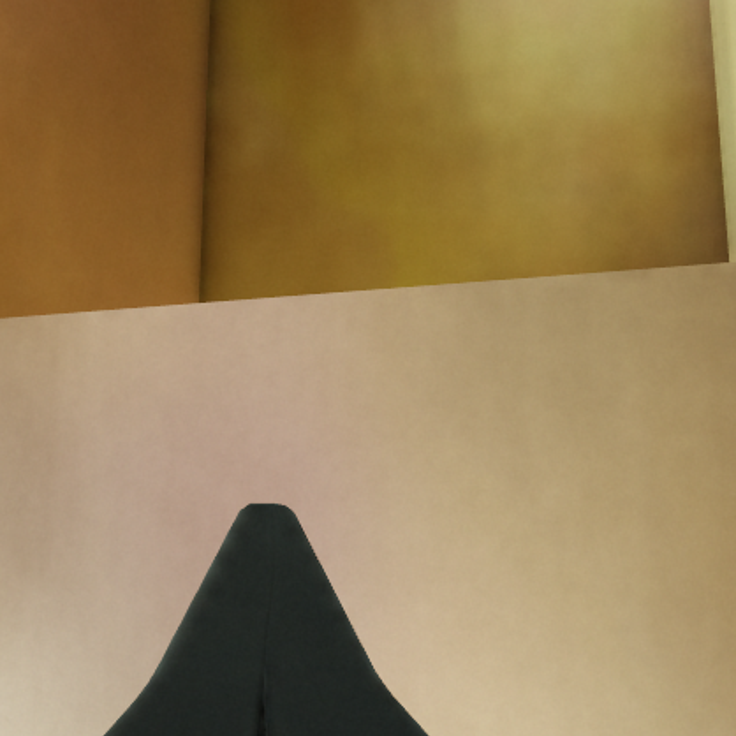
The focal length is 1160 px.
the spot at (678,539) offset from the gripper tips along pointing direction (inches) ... 4.4
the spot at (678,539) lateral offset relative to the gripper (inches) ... 3.7 right
